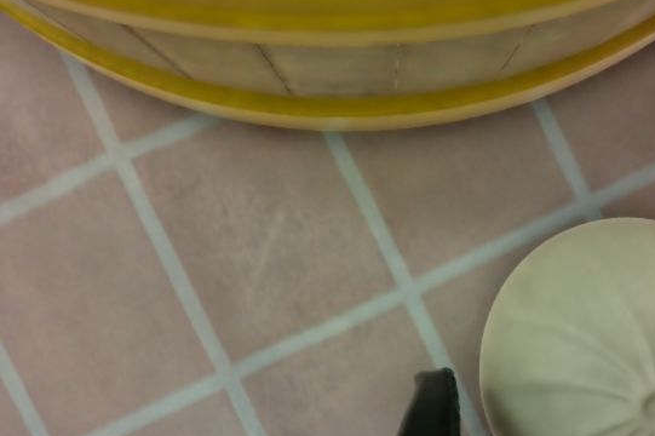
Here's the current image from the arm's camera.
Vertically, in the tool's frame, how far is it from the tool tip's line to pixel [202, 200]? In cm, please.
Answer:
up 2.8 centimeters
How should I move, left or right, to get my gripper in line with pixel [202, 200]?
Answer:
left
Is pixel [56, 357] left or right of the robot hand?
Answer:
left
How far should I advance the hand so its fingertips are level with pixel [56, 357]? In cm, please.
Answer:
1.7 centimeters
